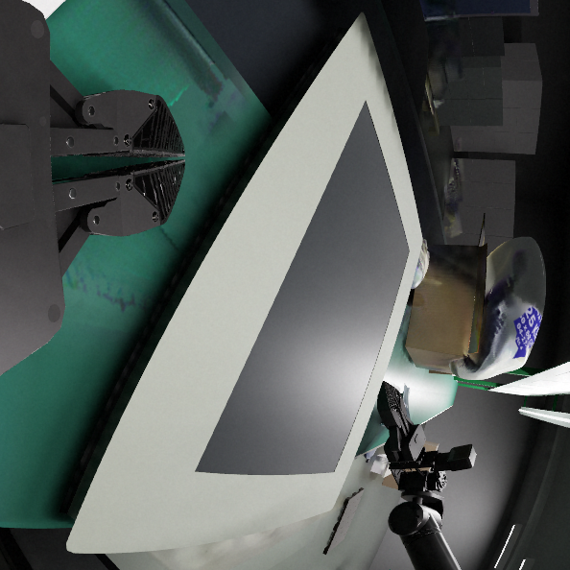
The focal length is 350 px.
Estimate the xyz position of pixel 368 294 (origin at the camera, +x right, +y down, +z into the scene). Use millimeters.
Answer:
(106, 13, 442)

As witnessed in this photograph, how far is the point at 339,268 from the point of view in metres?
0.353

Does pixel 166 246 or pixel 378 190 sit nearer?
pixel 166 246

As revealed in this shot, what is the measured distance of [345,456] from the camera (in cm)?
49.9

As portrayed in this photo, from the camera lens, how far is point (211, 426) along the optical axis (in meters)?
0.230

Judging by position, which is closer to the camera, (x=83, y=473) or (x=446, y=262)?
(x=83, y=473)

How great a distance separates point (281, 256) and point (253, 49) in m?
0.182

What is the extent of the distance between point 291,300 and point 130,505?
0.639 feet

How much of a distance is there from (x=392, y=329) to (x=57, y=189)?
557mm

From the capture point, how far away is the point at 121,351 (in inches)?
7.85

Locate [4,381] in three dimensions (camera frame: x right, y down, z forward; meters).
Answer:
(-0.142, 0.058, 0.138)

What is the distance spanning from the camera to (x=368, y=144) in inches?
14.33

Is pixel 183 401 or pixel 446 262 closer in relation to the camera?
pixel 183 401

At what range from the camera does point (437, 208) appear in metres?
1.047

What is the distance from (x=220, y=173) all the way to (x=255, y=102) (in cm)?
6.8

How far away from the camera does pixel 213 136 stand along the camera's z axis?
0.733ft

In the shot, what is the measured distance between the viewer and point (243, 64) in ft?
0.824
